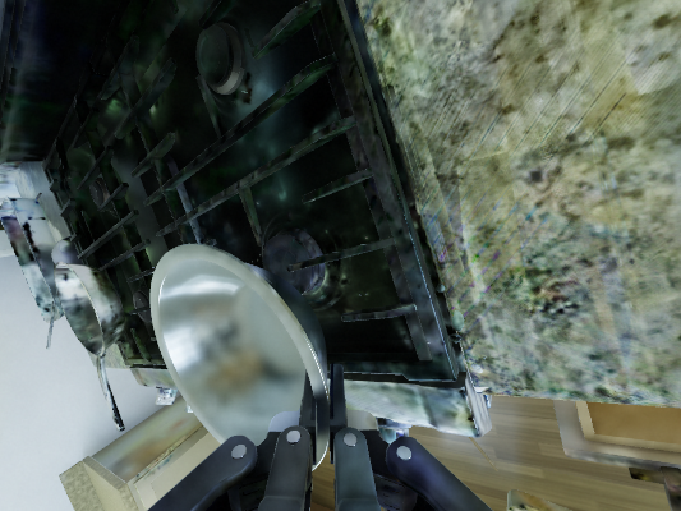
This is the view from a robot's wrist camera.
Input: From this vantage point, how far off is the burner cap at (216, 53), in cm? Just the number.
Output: 28.7
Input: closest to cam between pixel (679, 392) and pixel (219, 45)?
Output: pixel (679, 392)
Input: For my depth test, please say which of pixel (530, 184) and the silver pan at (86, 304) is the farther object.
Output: silver pan at (86, 304)
